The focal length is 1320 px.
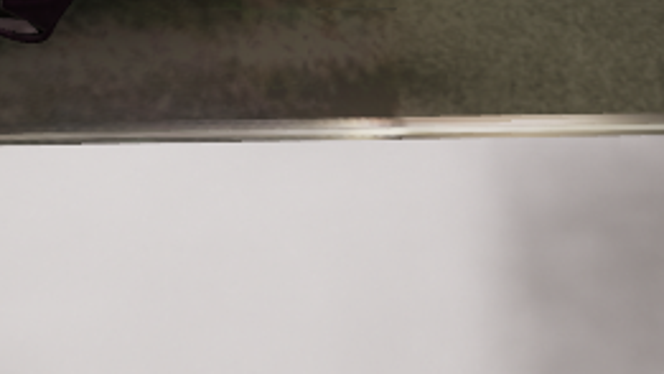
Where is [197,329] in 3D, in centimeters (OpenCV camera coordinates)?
(-4.1, 4.3, 40.4)

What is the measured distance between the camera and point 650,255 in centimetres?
42.0

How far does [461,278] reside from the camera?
41.5 cm

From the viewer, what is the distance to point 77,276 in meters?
0.42

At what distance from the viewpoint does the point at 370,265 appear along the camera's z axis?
0.42 meters

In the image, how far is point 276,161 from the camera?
1.482 ft

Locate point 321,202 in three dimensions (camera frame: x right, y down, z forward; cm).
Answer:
(-0.3, 0.5, 43.8)

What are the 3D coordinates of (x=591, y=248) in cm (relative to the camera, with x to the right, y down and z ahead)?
(8.4, 2.0, 42.3)

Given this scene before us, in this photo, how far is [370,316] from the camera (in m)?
0.41

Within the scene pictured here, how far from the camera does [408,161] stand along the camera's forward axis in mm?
451

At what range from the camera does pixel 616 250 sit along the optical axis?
422mm

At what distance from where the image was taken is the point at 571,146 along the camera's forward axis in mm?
454
